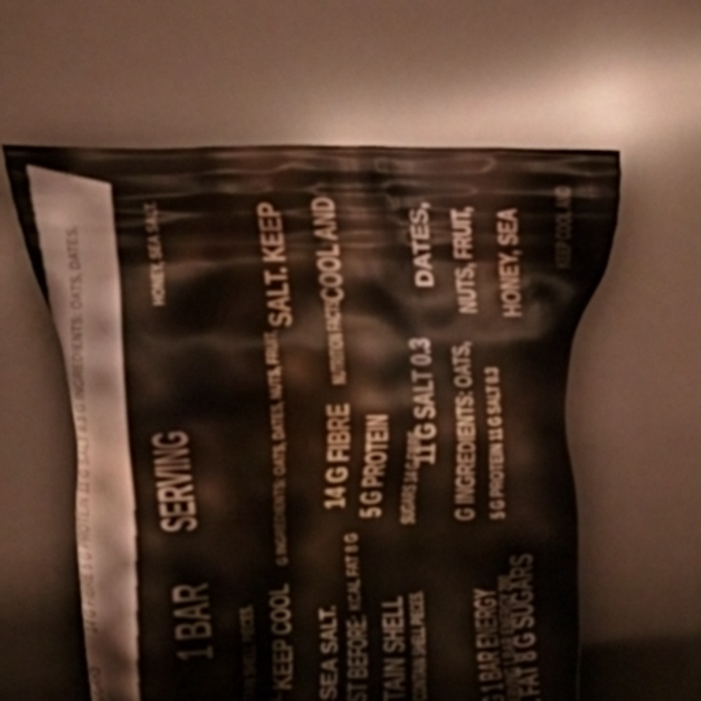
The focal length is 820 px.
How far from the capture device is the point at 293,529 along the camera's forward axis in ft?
0.29

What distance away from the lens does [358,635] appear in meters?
0.09

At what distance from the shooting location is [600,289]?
10.0 cm

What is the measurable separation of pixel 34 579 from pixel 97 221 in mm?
47

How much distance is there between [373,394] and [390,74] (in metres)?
0.04

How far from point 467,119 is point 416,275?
0.02m

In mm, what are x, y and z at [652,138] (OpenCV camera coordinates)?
(36, -25, 99)

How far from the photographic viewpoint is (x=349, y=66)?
0.320 feet

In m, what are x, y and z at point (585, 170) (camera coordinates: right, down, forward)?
(0.024, -0.019, 0.085)

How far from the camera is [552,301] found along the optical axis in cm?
8.8

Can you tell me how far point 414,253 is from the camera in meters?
0.09

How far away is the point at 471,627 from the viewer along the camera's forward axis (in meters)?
0.09

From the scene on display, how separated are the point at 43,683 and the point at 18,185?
6.2 cm

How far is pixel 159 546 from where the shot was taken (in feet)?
0.29
